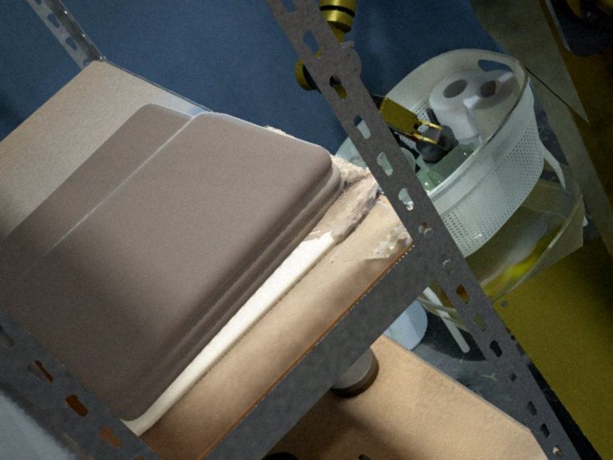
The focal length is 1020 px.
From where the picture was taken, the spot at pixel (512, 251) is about 6.7 ft away.
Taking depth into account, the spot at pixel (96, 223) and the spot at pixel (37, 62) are 2.8 ft apart.
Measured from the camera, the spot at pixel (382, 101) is 6.1 ft away.
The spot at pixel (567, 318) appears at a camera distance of 5.5 ft.
